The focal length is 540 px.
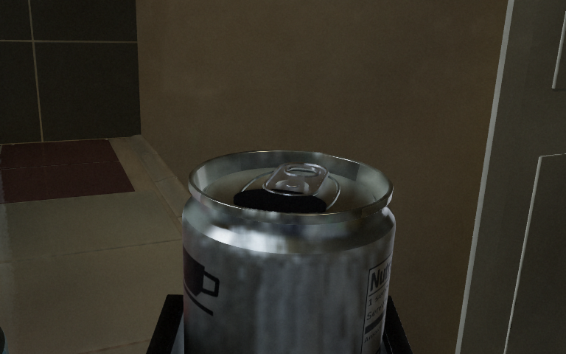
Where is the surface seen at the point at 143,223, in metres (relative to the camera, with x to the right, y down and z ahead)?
(-0.141, 0.047, 0.548)

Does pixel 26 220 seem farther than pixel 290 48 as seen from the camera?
No

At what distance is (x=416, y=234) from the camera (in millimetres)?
1222

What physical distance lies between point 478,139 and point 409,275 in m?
0.346

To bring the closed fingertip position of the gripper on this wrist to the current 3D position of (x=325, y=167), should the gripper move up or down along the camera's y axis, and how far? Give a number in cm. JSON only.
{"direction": "up", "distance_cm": 4.9}

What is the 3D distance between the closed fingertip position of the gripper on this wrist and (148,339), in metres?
0.212

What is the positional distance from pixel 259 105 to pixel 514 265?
0.828 m

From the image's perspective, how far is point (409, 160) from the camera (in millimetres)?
1154

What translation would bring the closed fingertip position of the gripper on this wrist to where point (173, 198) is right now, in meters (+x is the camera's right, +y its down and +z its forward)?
(-0.125, -0.022, 0.442)

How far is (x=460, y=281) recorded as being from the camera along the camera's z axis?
1.322 meters

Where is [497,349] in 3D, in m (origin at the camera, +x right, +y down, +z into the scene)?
(0.575, 0.460, 1.450)

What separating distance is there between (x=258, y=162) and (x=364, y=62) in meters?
0.915

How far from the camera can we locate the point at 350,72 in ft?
3.400

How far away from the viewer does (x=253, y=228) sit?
124 mm

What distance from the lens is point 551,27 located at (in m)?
1.204

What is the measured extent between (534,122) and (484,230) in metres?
0.278

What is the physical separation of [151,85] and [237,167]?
771mm

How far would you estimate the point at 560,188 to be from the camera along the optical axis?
1356 mm

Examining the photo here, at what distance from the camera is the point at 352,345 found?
134 mm

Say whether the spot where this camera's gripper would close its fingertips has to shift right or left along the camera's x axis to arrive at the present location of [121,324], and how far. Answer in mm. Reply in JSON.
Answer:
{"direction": "left", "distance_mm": 111}

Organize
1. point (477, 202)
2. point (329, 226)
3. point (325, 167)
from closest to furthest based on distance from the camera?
1. point (329, 226)
2. point (325, 167)
3. point (477, 202)

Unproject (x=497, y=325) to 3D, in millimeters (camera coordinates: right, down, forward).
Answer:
(561, 389, 1421)

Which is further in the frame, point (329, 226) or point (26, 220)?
point (26, 220)

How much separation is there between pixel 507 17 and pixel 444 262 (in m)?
0.565

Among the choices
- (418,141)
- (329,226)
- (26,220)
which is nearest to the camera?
(329,226)

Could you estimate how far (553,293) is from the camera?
4.811 ft
